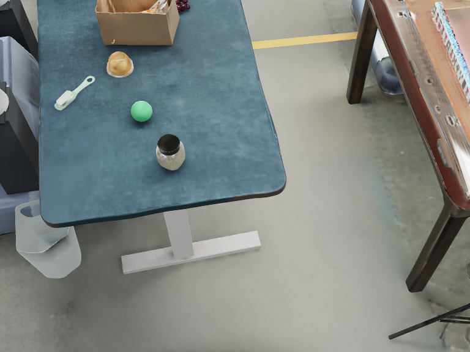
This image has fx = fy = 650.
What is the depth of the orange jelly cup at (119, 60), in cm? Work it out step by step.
True span: about 8.5 cm
Edge pixels: (119, 51), (119, 77)
Span in the image = 77 - 51 = 26 px
Depth = focal length * true span / span in the image = 650 * 8.5 / 26 = 212.5 cm
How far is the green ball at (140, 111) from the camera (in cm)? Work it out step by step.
True span: about 6.5 cm
Edge pixels: (130, 111), (152, 111)
Span in the image = 152 - 130 = 22 px
Depth = focal length * true span / span in the image = 650 * 6.5 / 22 = 192.0 cm
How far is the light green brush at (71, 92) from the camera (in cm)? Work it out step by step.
True span: about 16.4 cm
Edge pixels: (55, 108), (91, 75)
Span in the image = sqrt((91 - 55)^2 + (108 - 75)^2) = 49 px
Depth = focal length * true span / span in the image = 650 * 16.4 / 49 = 217.6 cm
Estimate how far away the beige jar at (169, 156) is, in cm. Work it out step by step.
True span: about 8.0 cm
Edge pixels: (157, 159), (184, 154)
Span in the image = sqrt((184 - 157)^2 + (159 - 154)^2) = 27 px
Depth = focal length * true span / span in the image = 650 * 8.0 / 27 = 192.6 cm
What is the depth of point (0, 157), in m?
2.228
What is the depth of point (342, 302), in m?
2.508
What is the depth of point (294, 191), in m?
2.765
